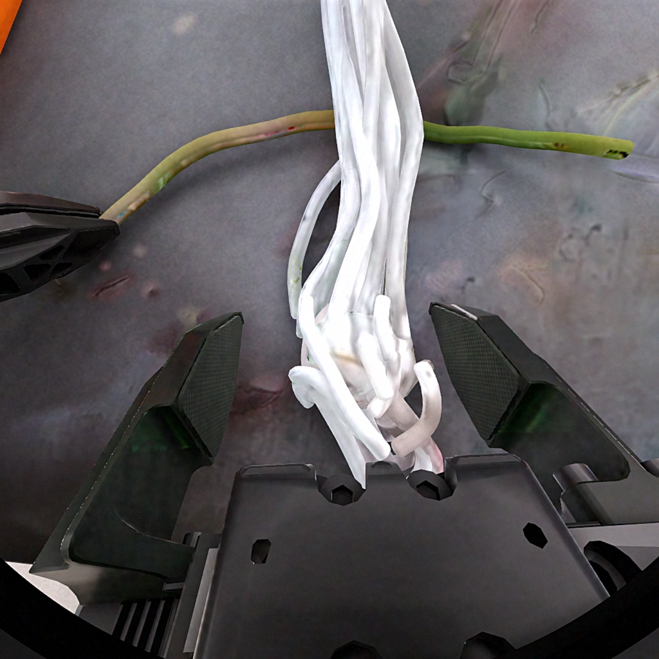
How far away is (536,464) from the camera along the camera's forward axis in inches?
2.55

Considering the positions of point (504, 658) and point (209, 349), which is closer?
point (504, 658)

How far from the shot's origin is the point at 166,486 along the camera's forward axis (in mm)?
61

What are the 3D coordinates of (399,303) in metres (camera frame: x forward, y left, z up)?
(0.089, -0.024, 0.009)

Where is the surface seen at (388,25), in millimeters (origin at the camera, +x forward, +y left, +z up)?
(97, -22, 112)

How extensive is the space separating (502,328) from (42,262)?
160 mm

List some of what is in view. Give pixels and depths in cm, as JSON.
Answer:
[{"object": "yellow-green stem", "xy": [154, 185], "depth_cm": 12.1}]

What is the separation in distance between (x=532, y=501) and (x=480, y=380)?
5.3cm

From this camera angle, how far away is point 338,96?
109 millimetres

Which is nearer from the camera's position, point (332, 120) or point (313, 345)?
point (313, 345)

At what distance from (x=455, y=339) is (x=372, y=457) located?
0.166ft

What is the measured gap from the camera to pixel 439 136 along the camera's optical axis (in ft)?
0.411

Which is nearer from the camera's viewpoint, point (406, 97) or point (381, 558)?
point (381, 558)

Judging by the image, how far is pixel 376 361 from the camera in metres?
0.082

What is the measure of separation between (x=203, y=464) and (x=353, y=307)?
6.7 cm

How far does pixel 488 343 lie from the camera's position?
2.77 inches

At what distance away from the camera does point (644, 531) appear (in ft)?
0.108

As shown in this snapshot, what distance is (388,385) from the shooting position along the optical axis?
0.263 ft
